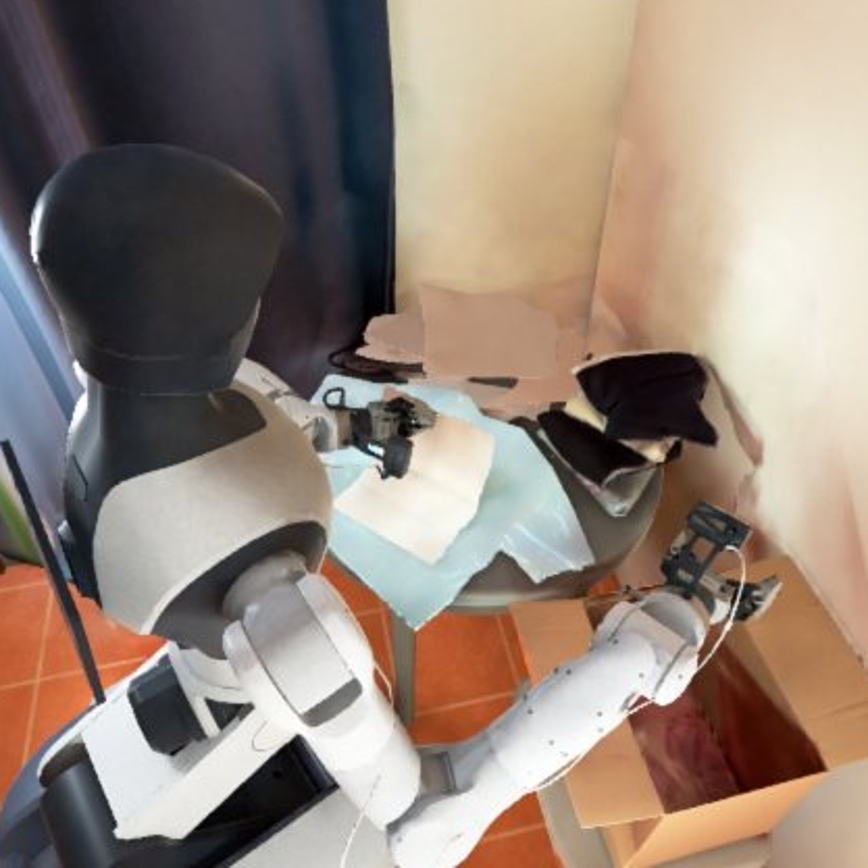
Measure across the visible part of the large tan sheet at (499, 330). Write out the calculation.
Physical size ~ 29.0 cm
Edges: (424, 328), (557, 332)
Apparent size = sqrt((557 - 424)**2 + (332 - 328)**2) = 133 px
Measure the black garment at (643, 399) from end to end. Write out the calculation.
Physical size ~ 19.7 cm
Edges: (587, 399), (703, 399)
Apparent size = 703 - 587 = 116 px
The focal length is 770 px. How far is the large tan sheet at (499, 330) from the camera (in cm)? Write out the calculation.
Distance = focal length * physical size / apparent size = 770 * 29.0 / 133 = 167.9 cm
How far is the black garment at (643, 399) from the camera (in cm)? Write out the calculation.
Distance = focal length * physical size / apparent size = 770 * 19.7 / 116 = 130.8 cm
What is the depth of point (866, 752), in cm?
102.8
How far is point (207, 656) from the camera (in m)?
1.04
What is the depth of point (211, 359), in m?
0.70
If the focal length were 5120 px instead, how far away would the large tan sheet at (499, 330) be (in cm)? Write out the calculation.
Distance = focal length * physical size / apparent size = 5120 * 29.0 / 133 = 1116.4 cm
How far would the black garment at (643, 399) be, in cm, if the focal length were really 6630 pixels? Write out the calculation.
Distance = focal length * physical size / apparent size = 6630 * 19.7 / 116 = 1126.0 cm
